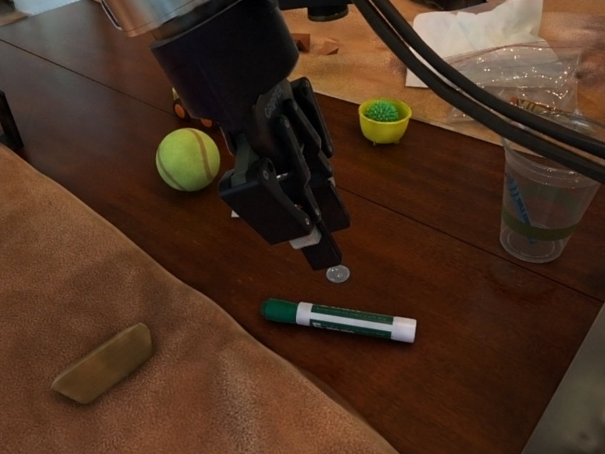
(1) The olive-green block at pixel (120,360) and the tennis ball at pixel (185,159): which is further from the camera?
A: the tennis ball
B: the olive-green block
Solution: A
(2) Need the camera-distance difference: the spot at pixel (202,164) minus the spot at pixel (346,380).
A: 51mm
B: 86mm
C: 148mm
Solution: C
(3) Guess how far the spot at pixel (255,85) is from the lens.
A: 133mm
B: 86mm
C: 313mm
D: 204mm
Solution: C
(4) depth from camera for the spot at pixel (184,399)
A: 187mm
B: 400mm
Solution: B
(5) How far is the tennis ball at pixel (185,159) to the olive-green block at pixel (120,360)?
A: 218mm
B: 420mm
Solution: A
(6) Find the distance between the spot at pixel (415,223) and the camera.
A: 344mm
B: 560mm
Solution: B
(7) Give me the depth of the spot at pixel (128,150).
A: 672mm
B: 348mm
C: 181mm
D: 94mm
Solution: A
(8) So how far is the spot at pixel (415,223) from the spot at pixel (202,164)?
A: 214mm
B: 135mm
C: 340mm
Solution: A
